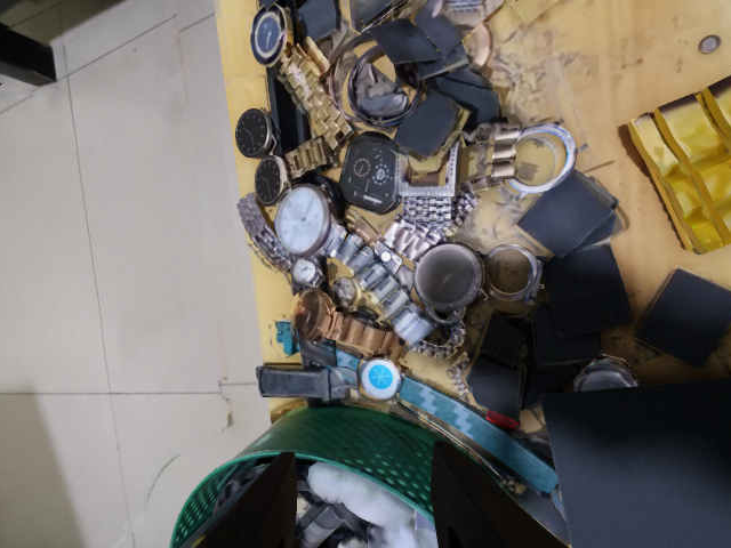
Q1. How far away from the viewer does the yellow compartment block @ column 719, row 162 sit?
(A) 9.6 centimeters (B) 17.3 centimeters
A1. B

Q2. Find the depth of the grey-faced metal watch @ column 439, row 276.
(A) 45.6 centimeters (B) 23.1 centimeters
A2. B

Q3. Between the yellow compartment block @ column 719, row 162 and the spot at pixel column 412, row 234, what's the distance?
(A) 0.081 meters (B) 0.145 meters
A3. B

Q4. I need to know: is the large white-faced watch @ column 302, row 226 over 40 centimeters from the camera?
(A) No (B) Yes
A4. A

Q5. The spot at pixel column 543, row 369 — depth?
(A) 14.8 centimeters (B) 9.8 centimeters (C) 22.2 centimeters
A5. C

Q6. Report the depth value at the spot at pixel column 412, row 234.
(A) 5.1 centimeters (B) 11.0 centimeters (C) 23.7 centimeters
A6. C

